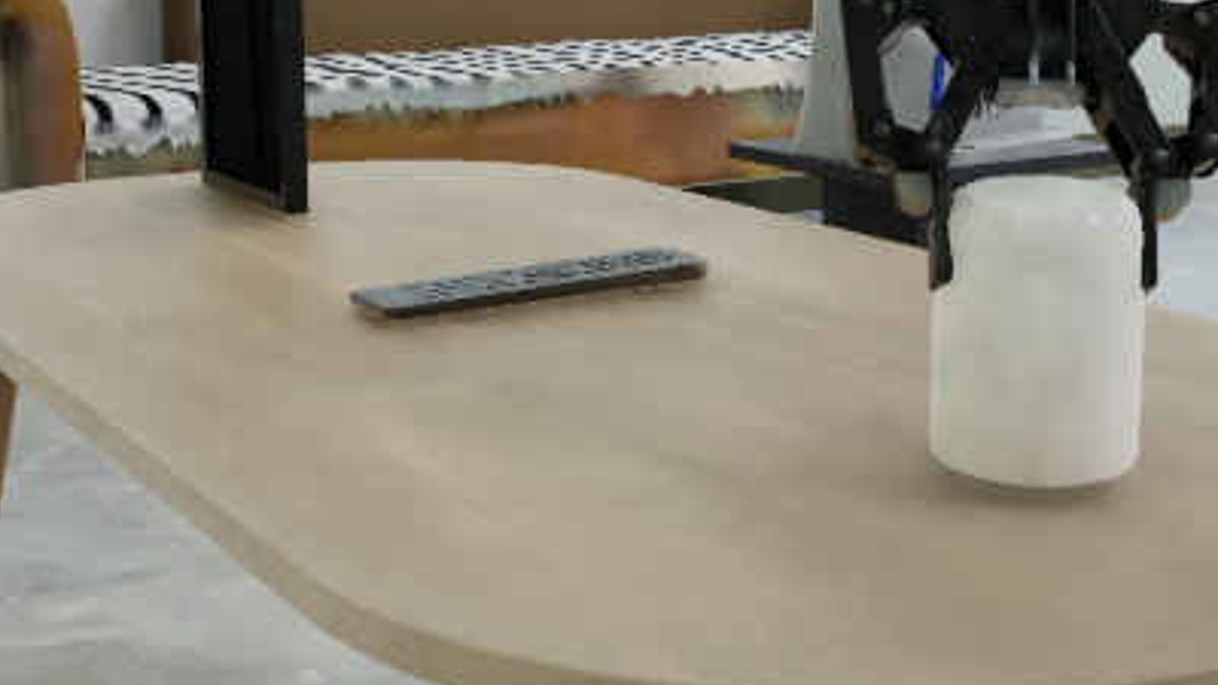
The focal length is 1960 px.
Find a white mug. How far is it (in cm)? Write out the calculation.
Location: (1067, 254)
Endpoints: (1038, 177), (1038, 487)
Span in pixels = 487 - 177 = 310 px
Real span ≈ 10.5 cm
Depth = focal length × real span / span in pixels = 1960 × 10.5 / 310 = 66.4 cm
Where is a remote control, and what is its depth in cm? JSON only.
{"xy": [549, 281], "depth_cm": 96.3}
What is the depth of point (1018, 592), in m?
0.57
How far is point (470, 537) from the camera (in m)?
0.62
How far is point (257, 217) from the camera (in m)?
1.21
